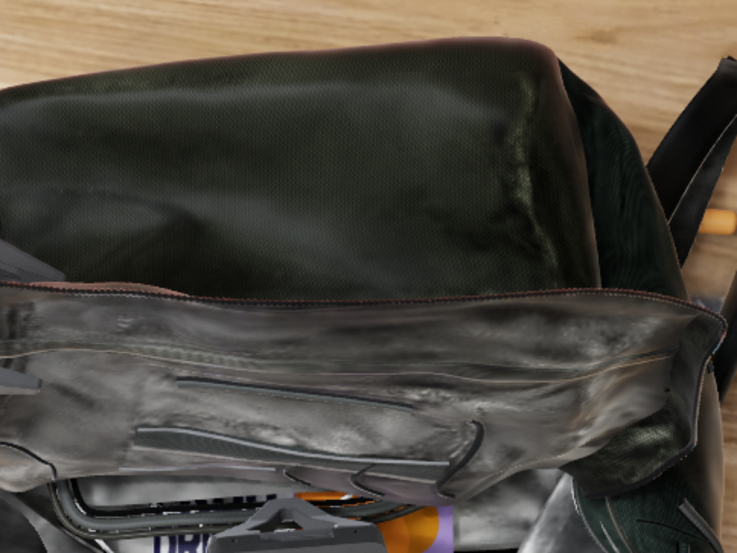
The camera sees pixel <724, 325> at a depth of 50.0 cm.
Along the camera's viewing axis, pixel <238, 296> is 66.8 cm out.
Given pixel <312, 421> and pixel <344, 259>, the farther one from the lens is pixel <344, 259>.
